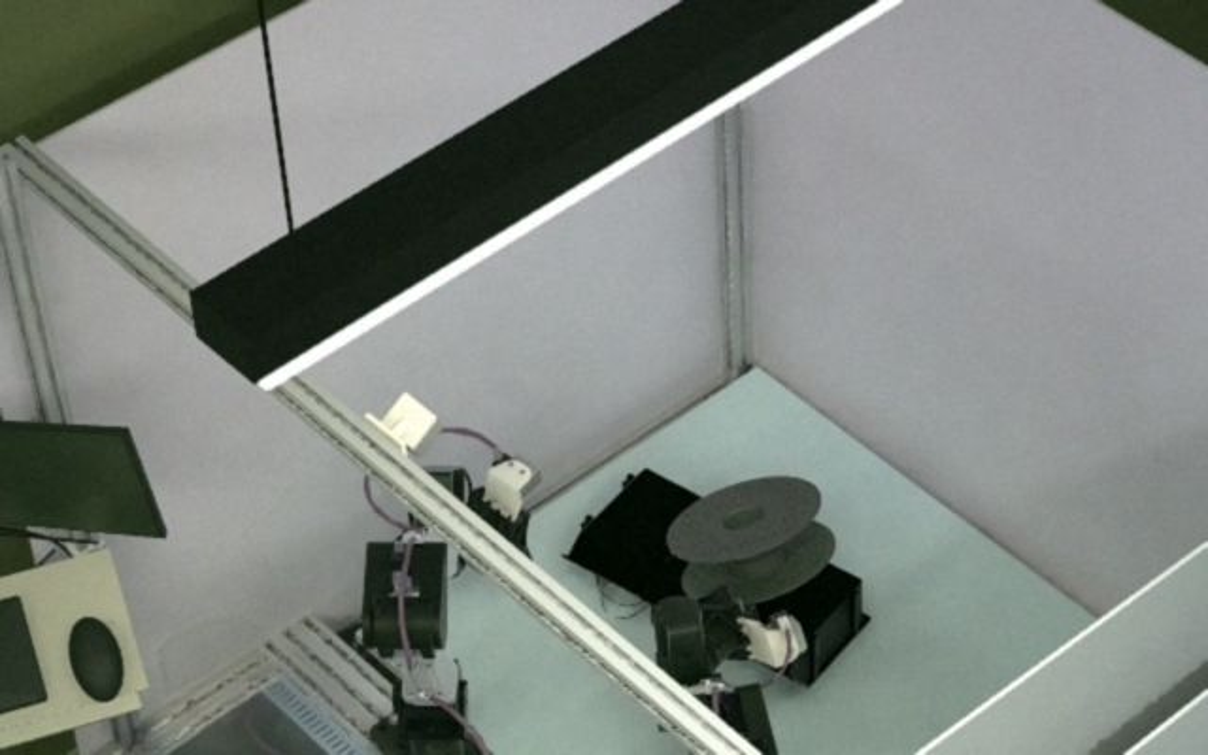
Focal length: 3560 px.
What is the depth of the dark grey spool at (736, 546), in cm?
436.9
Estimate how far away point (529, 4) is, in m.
4.257
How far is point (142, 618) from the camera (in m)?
4.384
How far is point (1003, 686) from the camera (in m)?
4.476
